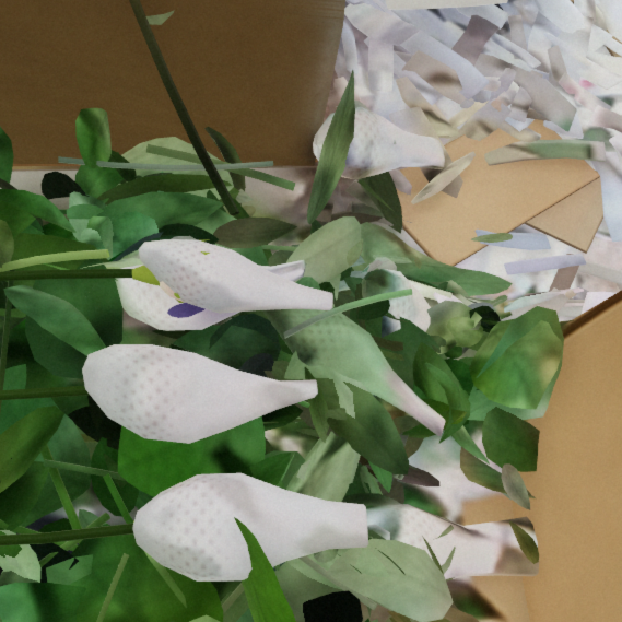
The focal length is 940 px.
What is the distance between the camera and the plant near 124,530?
(A) 230 mm
(B) 330 mm
-> B
Is the spot at pixel 7,488 farther from the camera than the spot at pixel 521,138, or is it the other way around?
(A) the spot at pixel 521,138
(B) the spot at pixel 7,488
-> A
If I'm looking through this camera, how far away is the spot at pixel 315,570?
(A) 587 mm
(B) 381 mm
-> B
Less than 210 mm from the camera: is that where the spot at pixel 32,502 is?
(A) No
(B) Yes
-> A
Estimate how far from the lens the spot at pixel 133,572 is.
(A) 209 mm
(B) 370 mm
-> B
